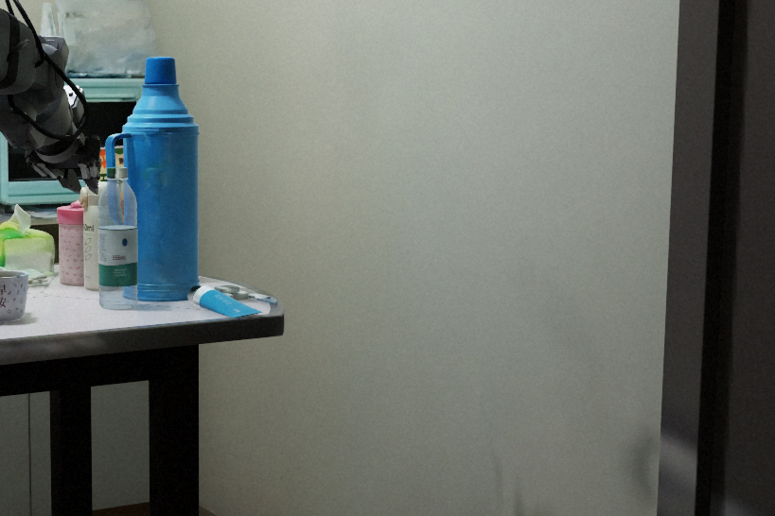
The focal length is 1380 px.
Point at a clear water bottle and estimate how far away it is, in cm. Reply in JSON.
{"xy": [123, 274], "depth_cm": 207.4}
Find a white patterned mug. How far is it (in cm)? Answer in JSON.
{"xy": [6, 301], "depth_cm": 196.3}
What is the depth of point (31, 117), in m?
1.449
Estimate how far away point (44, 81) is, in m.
1.438
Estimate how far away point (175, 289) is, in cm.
216.1
